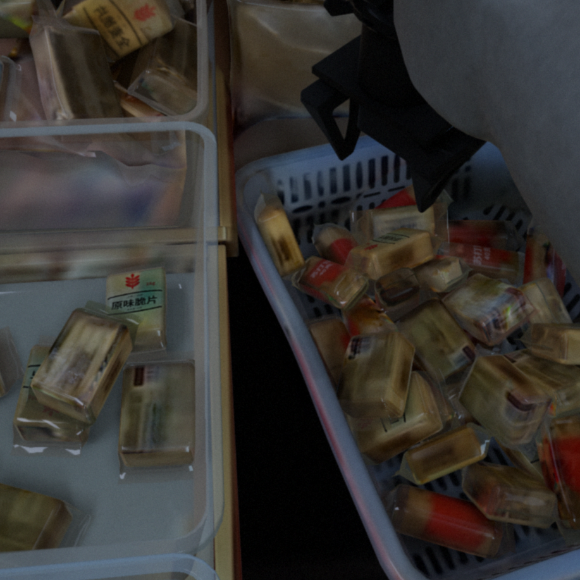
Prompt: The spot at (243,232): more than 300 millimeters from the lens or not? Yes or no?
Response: yes

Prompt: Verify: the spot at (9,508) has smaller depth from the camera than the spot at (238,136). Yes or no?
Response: yes

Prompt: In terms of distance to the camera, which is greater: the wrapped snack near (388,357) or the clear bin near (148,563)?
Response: the wrapped snack

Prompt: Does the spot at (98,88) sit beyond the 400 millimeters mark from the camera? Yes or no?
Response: yes

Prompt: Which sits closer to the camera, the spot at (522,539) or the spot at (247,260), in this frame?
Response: the spot at (522,539)

